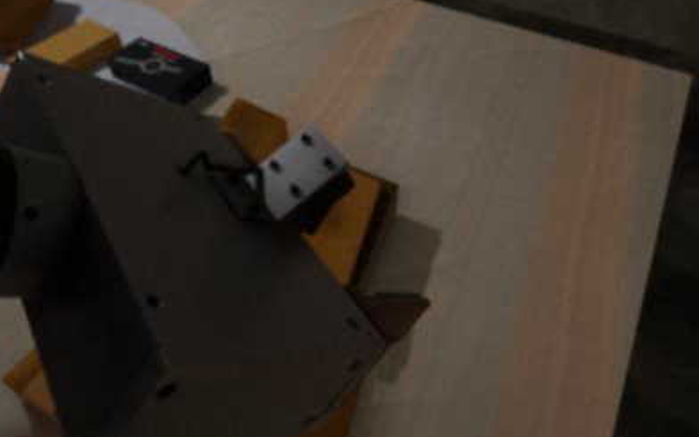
<question>Estimate depth: the cardboard box seen at (x=382, y=225).
[A] 36.3 cm
[B] 376.5 cm
[C] 79.2 cm
[D] 172.7 cm</question>
<answer>[C]</answer>
<question>How far is the black smartwatch box seen at (x=161, y=59) from me, looking through this camera?
[A] 356.8 cm
[B] 60.5 cm
[C] 197.5 cm
[D] 109.4 cm</question>
<answer>[D]</answer>
<question>Let me know the depth of point (x=84, y=38).
[A] 200.9 cm
[B] 349.7 cm
[C] 115.4 cm
[D] 66.3 cm</question>
<answer>[C]</answer>
<question>What's the depth to point (x=266, y=400)?
[A] 9.3 cm
[B] 15.3 cm</question>
<answer>[B]</answer>
<question>What's the camera's distance to point (x=257, y=420)?
[A] 15.8 cm
[B] 4.0 cm
[C] 7.9 cm</question>
<answer>[A]</answer>
<question>If I'm looking through this camera, how far away is point (x=134, y=47)?
[A] 112.2 cm
[B] 172.8 cm</question>
<answer>[A]</answer>
<question>In the actual world, the black smartwatch box seen at (x=161, y=59) is how far from the cardboard box seen at (x=382, y=225)?
[A] 123.7 cm
[B] 61.7 cm</question>
<answer>[B]</answer>
<question>I'd like the distance from the camera to point (x=13, y=91).
[A] 19.1 cm
[B] 31.5 cm
[C] 52.1 cm
[D] 86.1 cm</question>
<answer>[A]</answer>
